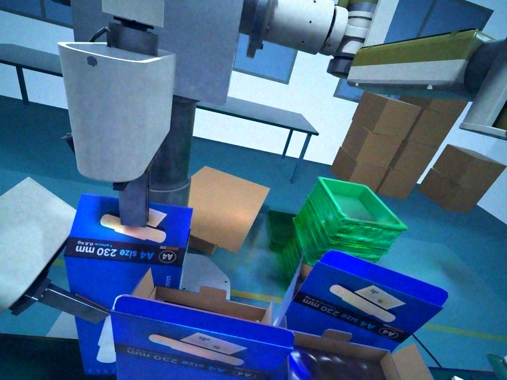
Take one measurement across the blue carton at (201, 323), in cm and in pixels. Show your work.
True span ≈ 14.3 cm
Opposite edges: (111, 323), (272, 323)
Apparent span = 272 - 111 = 161 px
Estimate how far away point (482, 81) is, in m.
0.268
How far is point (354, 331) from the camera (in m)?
0.284
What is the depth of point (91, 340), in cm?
35.3
